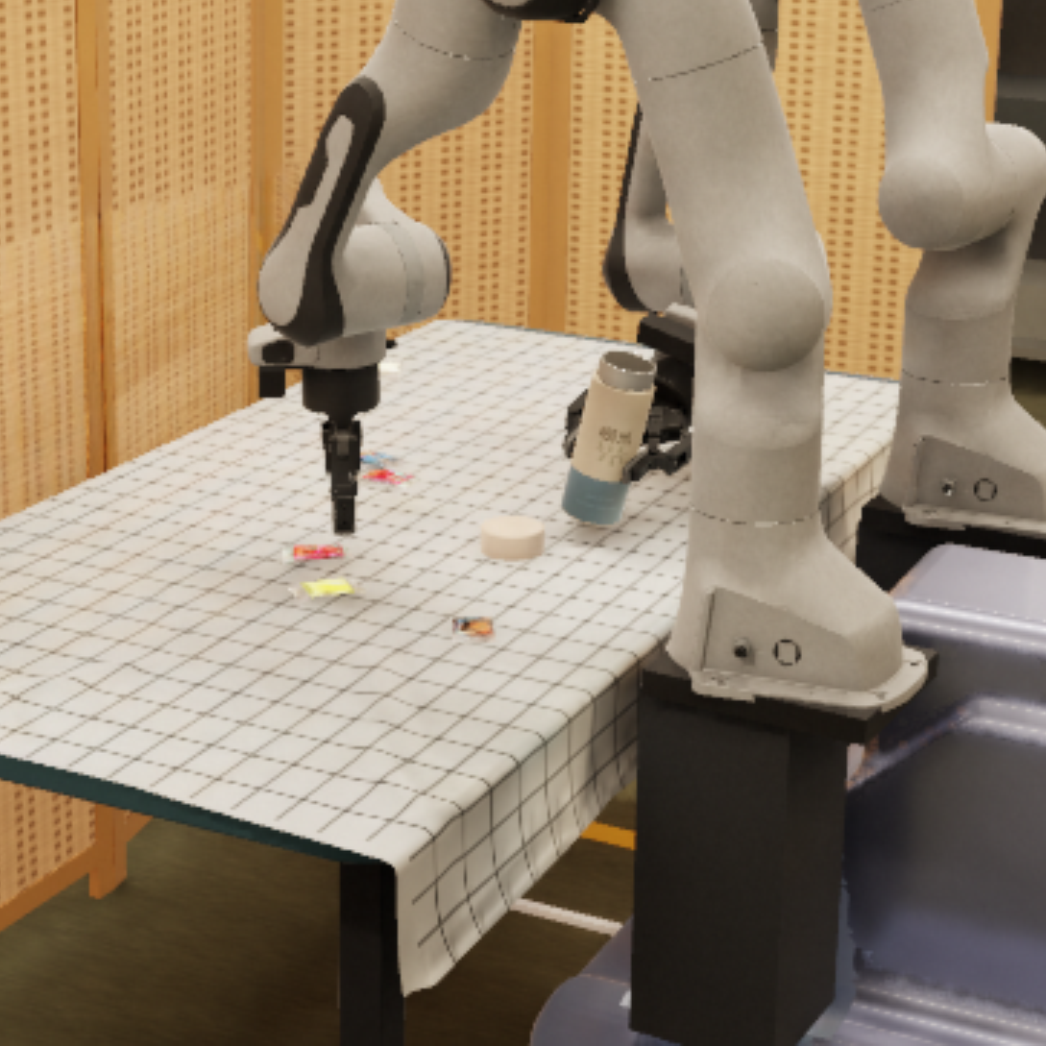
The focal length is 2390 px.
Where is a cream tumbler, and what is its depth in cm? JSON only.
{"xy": [595, 482], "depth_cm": 236.6}
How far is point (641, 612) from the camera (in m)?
2.21
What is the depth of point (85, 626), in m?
2.15
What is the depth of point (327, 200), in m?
2.07
